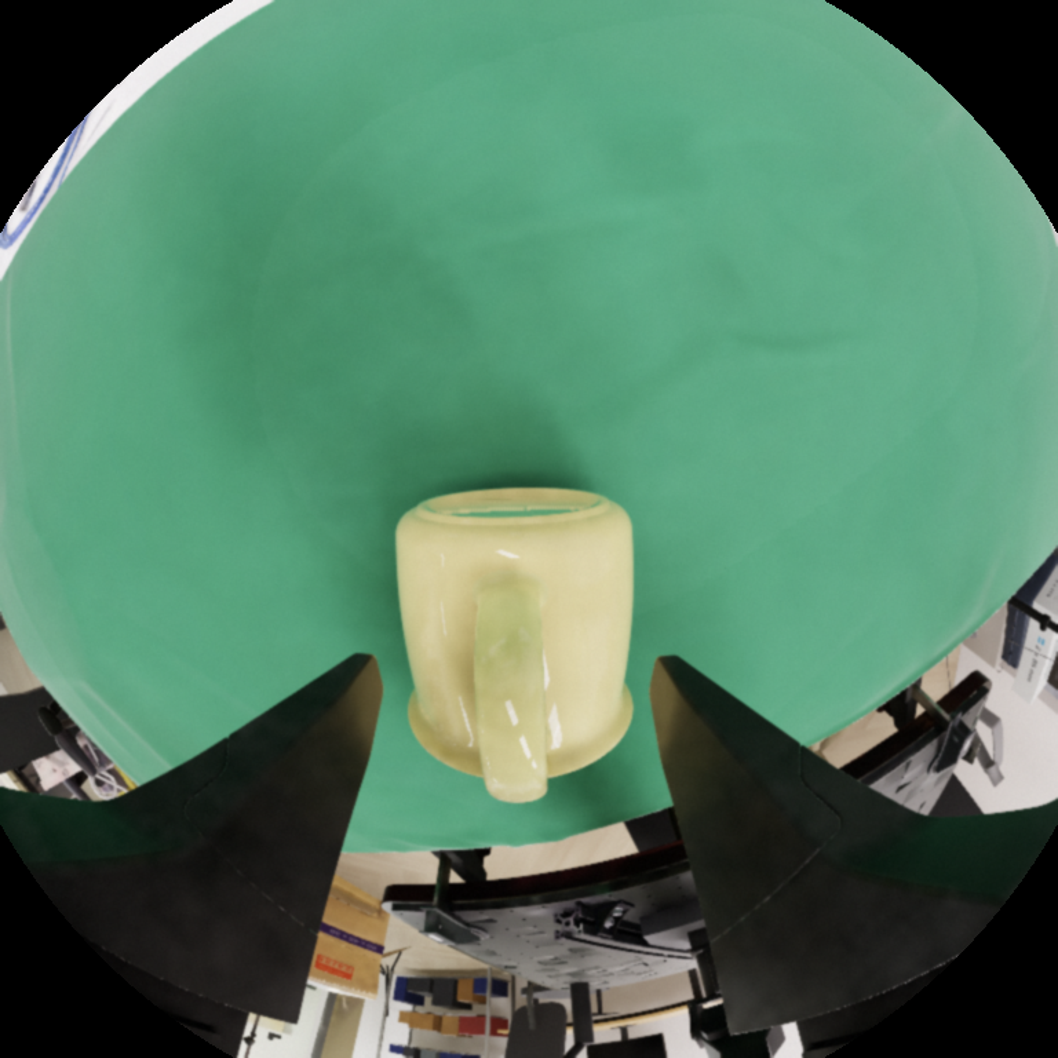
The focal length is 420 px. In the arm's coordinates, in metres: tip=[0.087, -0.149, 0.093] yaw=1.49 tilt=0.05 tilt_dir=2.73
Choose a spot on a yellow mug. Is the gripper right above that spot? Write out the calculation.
Yellow mug: at (496, 635)
Going straight down, the gripper lands at: (515, 646)
Error right in the picture ≈ -0.004 m
Error up in the picture ≈ 0.001 m
Picture right, in the arm's axes = (cos(yaw), sin(yaw)) = (cos(1.49), sin(1.49)) = (0.081, 0.997)
Picture up, in the arm's axes = (-sin(yaw), cos(yaw)) = (-0.997, 0.081)
Move = error right × picture right + error up × picture up = -0.004 × (0.081, 0.997) + 0.001 × (-0.997, 0.081) = (-0.001, -0.004) m
Target = tip + move = (0.087, -0.149) + (-0.001, -0.004) = (0.086, -0.153) m
Distance to move = √((-0.001)² + (-0.004)²) = 0.004 m
Lined up (within 0.02 m)? 0.004 < 0.02, so yes
